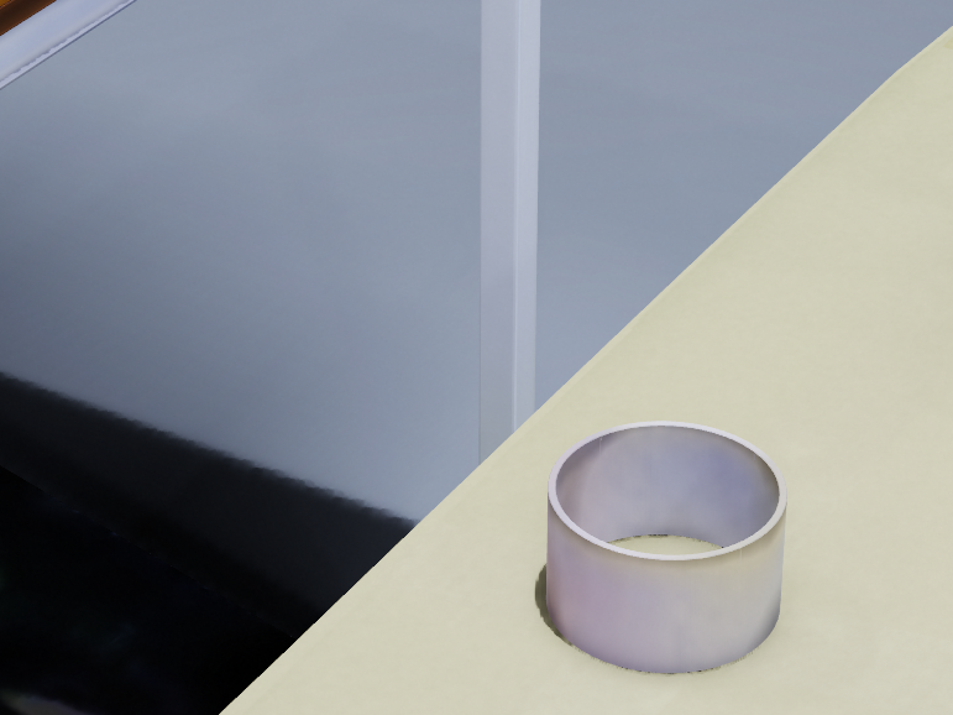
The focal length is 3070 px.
The range from the camera to the pale hollow cylinder seen at 717,624 is one hundred three centimetres.
The span of the pale hollow cylinder seen at 717,624 from edge to edge is eight centimetres.
